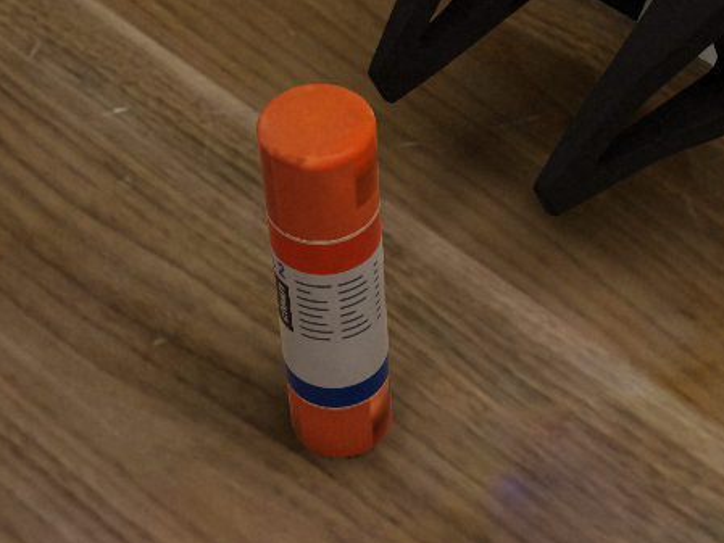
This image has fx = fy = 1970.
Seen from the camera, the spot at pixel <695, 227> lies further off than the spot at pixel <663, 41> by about 4.0 inches.
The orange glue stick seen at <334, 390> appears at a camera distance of 19.0 inches.
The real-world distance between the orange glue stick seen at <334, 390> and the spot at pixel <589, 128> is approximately 3.5 inches.
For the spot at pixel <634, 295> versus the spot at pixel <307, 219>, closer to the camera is the spot at pixel <307, 219>.
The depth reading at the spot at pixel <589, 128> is 18.0 inches.
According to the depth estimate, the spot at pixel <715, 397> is 20.1 inches from the camera.
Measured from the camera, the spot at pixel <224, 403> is 20.4 inches away.
